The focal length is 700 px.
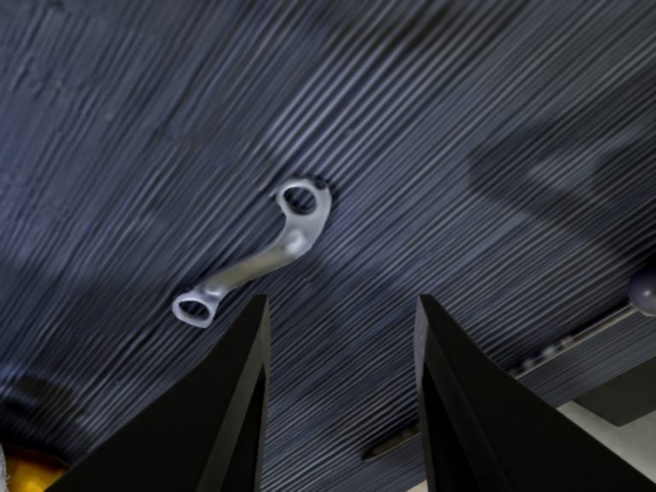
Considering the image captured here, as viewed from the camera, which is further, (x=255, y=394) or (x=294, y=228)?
(x=294, y=228)

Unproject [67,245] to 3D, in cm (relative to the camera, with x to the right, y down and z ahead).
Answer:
(-8.2, 0.0, 22.0)

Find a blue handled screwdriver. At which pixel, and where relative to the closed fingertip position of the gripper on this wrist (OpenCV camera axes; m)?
(642,292), offset (0.091, -0.001, 0.058)

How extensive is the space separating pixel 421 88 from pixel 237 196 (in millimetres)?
63

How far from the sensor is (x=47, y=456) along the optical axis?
308 mm

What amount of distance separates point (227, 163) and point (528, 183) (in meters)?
0.09

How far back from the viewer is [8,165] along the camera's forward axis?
0.651 feet

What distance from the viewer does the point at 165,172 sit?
198 millimetres

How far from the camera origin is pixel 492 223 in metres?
0.21

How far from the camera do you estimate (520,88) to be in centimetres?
17.5

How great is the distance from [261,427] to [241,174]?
8.3 centimetres

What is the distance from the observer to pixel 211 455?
9.0 cm

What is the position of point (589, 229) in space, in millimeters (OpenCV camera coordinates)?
(78, -5, 207)

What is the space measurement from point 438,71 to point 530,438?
4.17 inches

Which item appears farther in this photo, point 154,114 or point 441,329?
point 154,114

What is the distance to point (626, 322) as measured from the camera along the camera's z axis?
0.774 feet

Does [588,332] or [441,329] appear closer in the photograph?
[441,329]

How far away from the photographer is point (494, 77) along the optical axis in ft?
0.57
